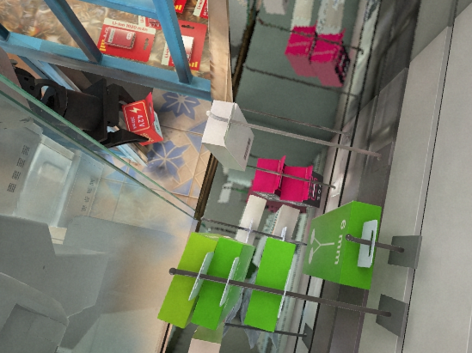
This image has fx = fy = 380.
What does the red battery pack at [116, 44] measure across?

about 10.9 centimetres

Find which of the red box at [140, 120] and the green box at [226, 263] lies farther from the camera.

the red box

